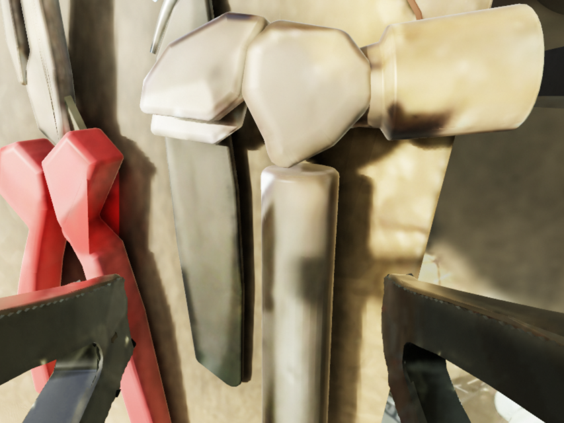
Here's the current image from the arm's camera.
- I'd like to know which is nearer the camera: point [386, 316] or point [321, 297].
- point [386, 316]
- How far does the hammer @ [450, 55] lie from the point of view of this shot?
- around 85mm
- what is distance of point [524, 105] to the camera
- around 87mm
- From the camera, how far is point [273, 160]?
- around 101mm
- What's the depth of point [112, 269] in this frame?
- around 136mm
